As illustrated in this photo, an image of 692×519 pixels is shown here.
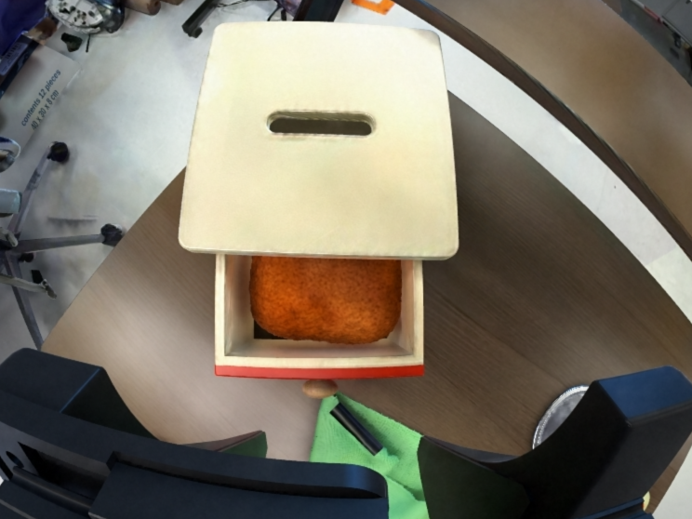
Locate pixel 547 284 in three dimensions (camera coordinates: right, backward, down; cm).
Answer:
(17.9, -31.2, 2.5)

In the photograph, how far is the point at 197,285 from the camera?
0.29 m

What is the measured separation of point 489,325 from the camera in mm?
303

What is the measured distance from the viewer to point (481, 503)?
7.8cm

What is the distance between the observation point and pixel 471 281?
0.31 m

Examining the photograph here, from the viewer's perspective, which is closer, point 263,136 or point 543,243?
point 263,136

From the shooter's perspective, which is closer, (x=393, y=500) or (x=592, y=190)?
(x=393, y=500)

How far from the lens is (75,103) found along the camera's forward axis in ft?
3.46

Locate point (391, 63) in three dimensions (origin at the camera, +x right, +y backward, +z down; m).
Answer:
(0.028, -0.210, -0.117)

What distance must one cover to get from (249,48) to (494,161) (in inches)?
9.14

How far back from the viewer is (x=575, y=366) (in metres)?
0.30

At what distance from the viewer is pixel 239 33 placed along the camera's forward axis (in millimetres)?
208

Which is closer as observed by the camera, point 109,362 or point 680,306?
point 109,362

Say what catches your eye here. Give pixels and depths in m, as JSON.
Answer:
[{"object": "wooden box", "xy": [343, 96], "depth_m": 0.205}]

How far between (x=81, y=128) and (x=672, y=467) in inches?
64.28

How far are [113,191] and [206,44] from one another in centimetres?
59.1

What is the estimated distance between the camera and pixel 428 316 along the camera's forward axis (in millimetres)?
301

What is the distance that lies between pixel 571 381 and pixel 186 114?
1.18m
